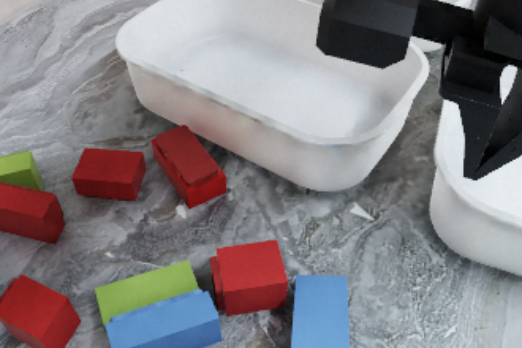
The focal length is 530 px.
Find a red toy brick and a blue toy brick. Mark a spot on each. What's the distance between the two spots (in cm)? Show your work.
Red toy brick: at (242, 288), depth ≈ 30.4 cm
Blue toy brick: at (184, 326), depth ≈ 28.5 cm
Difference in the image plane ≈ 3.7 cm
Depth difference = 30.4 − 28.5 = 1.9 cm
Total distance = √(difference in the image plane² + depth difference²) = √(3.7² + 1.9²) = 4.2 cm
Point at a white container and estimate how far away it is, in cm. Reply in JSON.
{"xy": [222, 79], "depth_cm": 47.3}
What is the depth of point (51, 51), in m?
0.496
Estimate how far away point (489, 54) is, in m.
0.209
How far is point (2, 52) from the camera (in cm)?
49.3
